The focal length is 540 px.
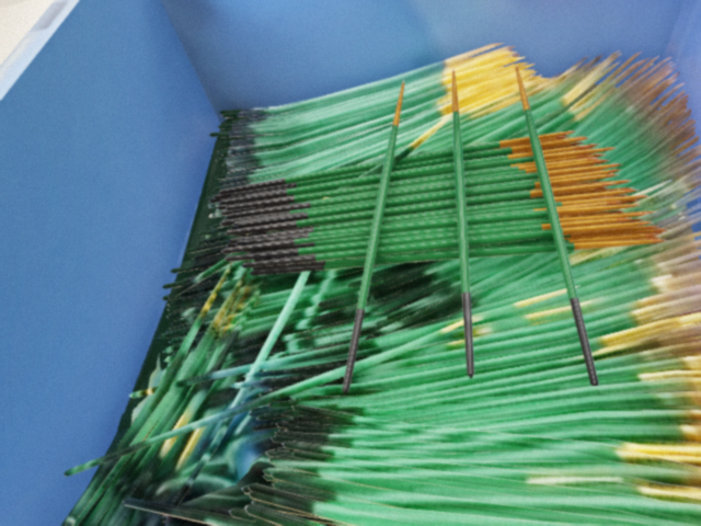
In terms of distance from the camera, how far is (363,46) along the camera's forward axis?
309 mm

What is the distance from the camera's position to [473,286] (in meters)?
0.242

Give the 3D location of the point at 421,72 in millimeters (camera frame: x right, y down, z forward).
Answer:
(41, -110, 313)

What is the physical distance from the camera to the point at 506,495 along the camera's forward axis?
15.7 centimetres

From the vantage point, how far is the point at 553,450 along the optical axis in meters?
0.168

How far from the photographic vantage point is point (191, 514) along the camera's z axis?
0.544 feet

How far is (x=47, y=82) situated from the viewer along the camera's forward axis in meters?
0.211

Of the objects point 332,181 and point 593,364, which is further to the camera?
point 332,181

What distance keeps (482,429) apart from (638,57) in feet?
0.769

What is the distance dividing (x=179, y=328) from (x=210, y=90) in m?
0.164

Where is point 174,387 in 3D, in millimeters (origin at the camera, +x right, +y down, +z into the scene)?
(-74, 52, 227)

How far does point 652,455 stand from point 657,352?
4.7 cm

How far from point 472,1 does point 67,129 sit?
0.207m

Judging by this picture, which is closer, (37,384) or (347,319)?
(37,384)

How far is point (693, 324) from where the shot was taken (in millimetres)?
205

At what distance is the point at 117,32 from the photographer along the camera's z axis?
0.256 metres

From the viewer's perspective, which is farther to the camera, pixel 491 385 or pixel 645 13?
pixel 645 13
